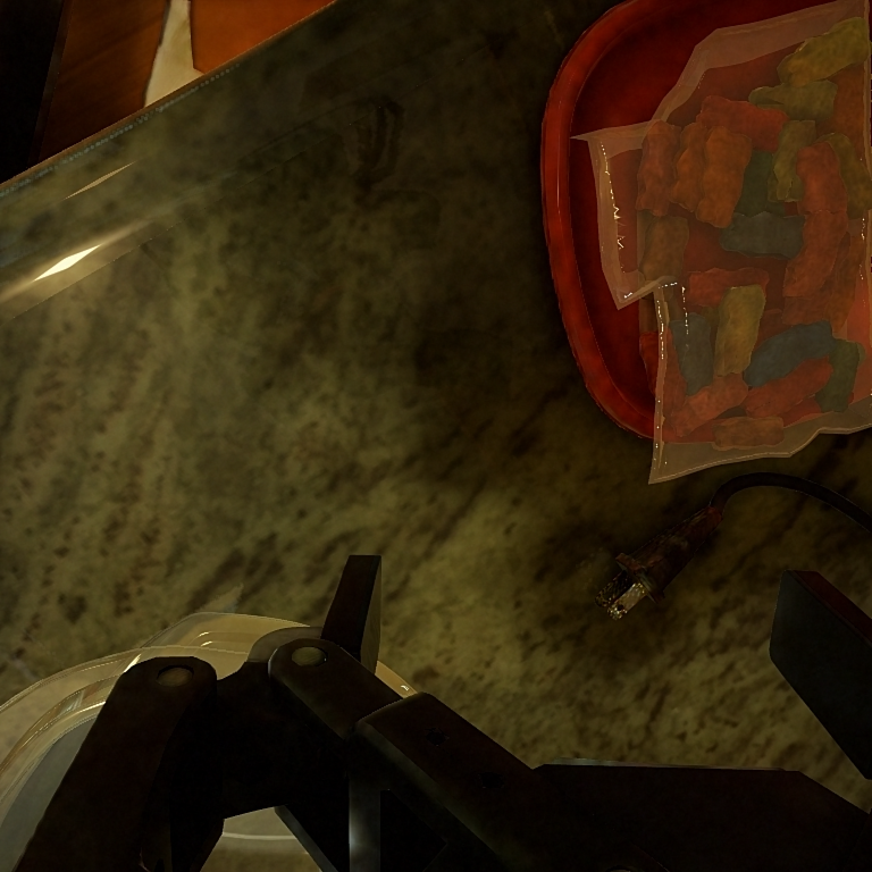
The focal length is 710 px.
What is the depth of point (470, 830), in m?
0.07
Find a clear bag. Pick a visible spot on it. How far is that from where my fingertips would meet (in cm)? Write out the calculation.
Where the fingertips would meet: at (568, 577), depth ~ 16.5 cm
Clear bag: at (754, 202), depth ~ 23.2 cm
Ahead = object depth - fingertip depth = 23.2 - 16.5 = 6.7 cm
Right of the fingertips ~ 7.3 cm
Down from the fingertips ~ -10.9 cm
Total distance = sqrt(ahead**2 + right**2 + down**2) = sqrt(6.7**2 + 7.3**2 + (-10.9)**2) = 14.7 cm
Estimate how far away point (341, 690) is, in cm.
9.9
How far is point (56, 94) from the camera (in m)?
1.00
